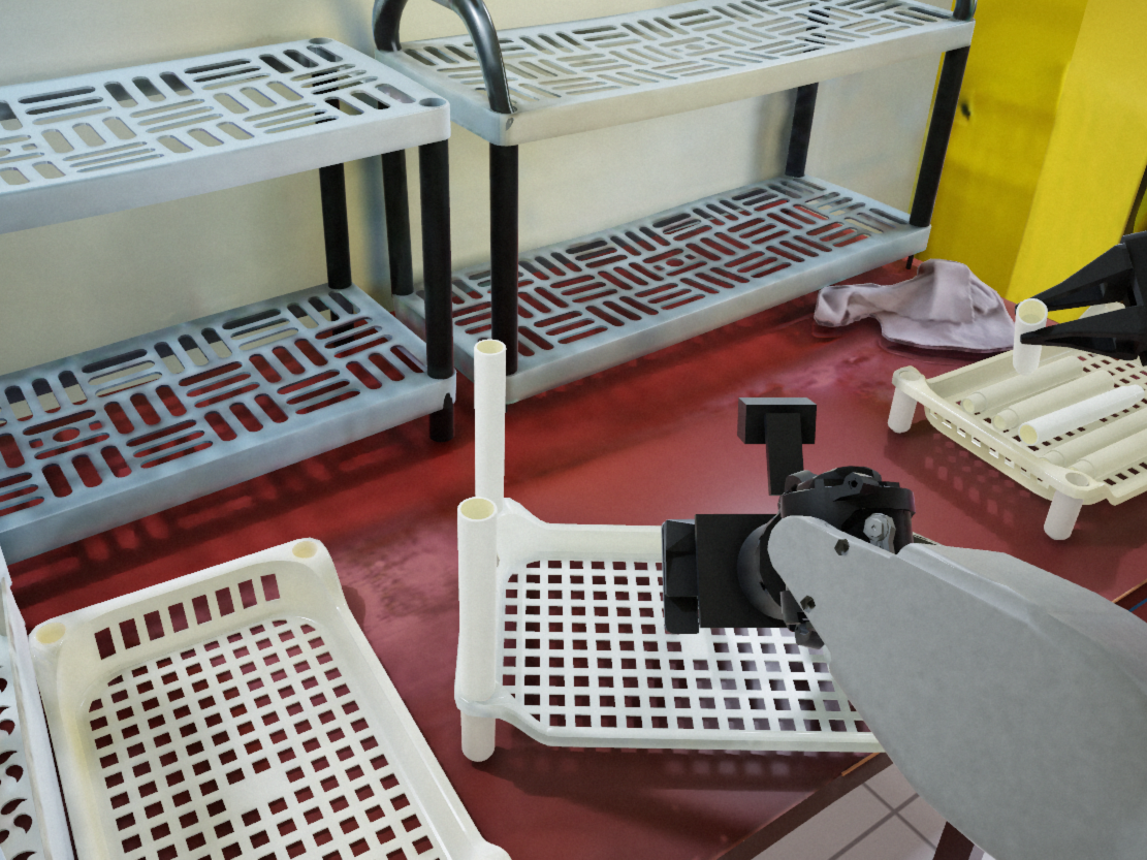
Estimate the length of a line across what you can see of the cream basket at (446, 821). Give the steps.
True size ≈ 19.0 cm
Edge pixels: (60, 780), (401, 699)
Apparent size = √((401 - 60)² + (780 - 699)²) = 350 px
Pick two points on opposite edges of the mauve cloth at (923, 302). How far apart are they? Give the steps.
True size ≈ 20.2 cm
Edge pixels: (817, 293), (1006, 310)
Apparent size = √((1006 - 817)² + (310 - 293)²) = 190 px
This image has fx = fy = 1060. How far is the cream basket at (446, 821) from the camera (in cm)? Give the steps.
Depth = focal length · true size / apparent size = 1060 · 19.0 / 350 = 57.5 cm
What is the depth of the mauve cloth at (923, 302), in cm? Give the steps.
Depth = focal length · true size / apparent size = 1060 · 20.2 / 190 = 112.7 cm
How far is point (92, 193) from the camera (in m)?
0.632
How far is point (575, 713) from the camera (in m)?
0.632
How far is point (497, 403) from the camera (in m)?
0.679
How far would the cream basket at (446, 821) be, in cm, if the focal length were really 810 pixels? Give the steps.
Depth = focal length · true size / apparent size = 810 · 19.0 / 350 = 44.0 cm
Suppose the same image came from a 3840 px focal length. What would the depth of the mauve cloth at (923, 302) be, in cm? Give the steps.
Depth = focal length · true size / apparent size = 3840 · 20.2 / 190 = 408.3 cm
